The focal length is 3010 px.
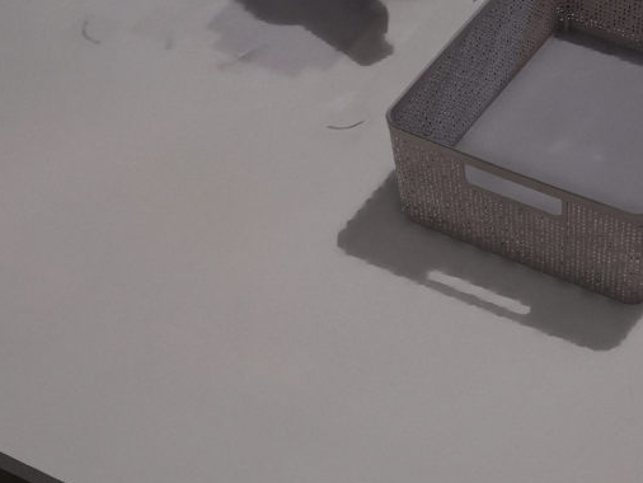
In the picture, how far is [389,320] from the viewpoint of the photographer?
9.016 ft

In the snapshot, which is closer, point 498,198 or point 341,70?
point 498,198

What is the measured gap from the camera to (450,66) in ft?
9.35

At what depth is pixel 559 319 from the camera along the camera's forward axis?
273.8 cm

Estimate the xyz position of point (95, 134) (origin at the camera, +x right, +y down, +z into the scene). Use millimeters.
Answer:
(-221, -105, 2952)

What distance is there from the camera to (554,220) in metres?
2.72

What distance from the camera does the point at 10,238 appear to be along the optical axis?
2.85 metres

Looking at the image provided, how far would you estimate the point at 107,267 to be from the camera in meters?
2.82

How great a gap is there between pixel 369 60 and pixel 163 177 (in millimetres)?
257

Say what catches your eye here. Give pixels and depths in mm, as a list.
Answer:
- grey container [500,121]: 2929 mm

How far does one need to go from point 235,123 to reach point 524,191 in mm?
300

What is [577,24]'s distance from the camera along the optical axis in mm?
3018

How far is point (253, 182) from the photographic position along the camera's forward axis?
2891mm

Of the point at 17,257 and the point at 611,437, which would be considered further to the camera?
the point at 17,257

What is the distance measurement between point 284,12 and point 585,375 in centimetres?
58.9

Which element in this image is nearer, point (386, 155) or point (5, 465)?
point (5, 465)

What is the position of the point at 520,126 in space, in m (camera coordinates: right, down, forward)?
(0.193, -0.112, 2.922)

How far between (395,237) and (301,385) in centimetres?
20.6
